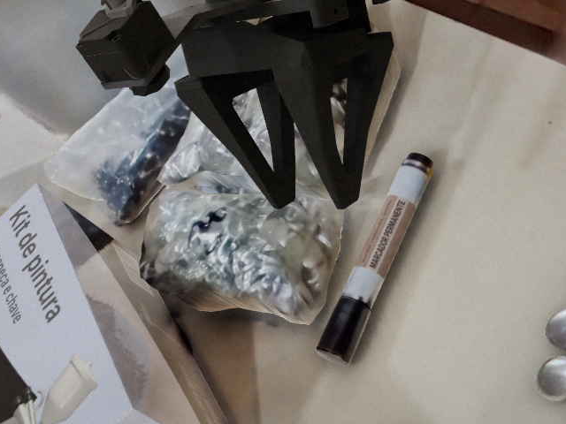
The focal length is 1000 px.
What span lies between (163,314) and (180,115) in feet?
0.52

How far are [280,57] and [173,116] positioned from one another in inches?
12.07

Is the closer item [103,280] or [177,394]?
[177,394]

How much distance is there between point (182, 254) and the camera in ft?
1.90

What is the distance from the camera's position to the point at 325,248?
0.57 metres

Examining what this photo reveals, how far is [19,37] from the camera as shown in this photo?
678mm

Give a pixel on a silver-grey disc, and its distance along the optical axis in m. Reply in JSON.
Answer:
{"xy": [559, 369], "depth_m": 0.455}

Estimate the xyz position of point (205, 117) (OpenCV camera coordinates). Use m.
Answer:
(-0.036, -0.044, 0.461)

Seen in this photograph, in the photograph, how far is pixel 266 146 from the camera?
1.900 ft

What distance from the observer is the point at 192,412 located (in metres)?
0.53

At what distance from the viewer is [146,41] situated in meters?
0.38

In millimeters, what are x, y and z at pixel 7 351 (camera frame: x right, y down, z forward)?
(-153, 78, 555)

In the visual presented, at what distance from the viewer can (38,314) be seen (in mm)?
556

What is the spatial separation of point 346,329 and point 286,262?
52 mm

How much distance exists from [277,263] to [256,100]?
0.12 metres

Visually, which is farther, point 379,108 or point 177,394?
point 379,108

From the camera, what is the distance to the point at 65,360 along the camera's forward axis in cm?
51.8

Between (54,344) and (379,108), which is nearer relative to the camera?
(54,344)
